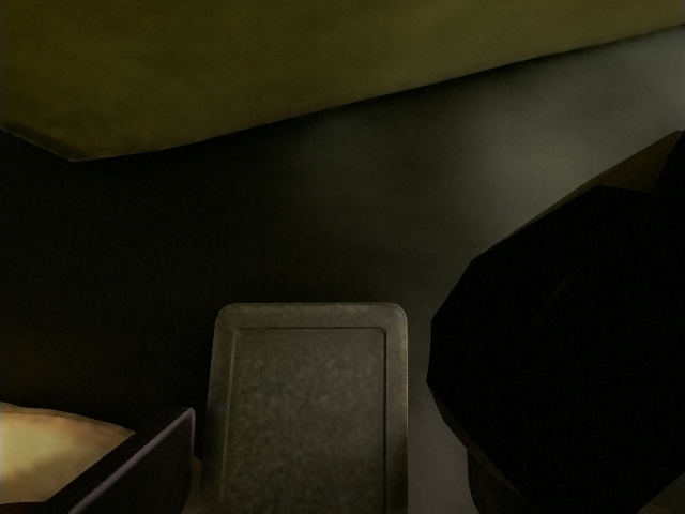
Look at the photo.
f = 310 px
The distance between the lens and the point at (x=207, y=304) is 0.108 meters.
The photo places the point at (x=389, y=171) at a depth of 0.118 meters.
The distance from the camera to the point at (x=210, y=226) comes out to 0.112 meters.
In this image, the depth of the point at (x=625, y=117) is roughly 0.125 meters.
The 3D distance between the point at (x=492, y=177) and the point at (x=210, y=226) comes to 0.109 meters.
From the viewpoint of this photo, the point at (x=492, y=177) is 0.119 meters away.
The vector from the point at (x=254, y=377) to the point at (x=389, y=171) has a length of 0.085 meters.
